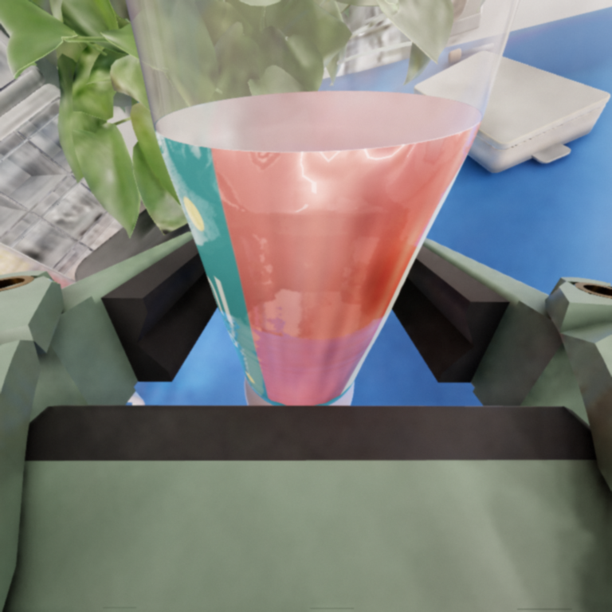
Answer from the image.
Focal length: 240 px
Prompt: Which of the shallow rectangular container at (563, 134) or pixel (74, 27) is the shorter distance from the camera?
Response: pixel (74, 27)

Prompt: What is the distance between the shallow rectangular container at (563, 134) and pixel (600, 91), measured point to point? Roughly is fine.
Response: about 4 cm

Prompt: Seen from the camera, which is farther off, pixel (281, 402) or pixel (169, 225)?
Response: pixel (169, 225)

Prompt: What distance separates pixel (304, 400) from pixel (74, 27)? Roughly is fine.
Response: about 31 cm

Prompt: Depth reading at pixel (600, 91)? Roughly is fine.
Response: about 21 cm

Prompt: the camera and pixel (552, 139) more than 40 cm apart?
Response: nope

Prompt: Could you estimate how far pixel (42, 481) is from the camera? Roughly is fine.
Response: about 2 cm

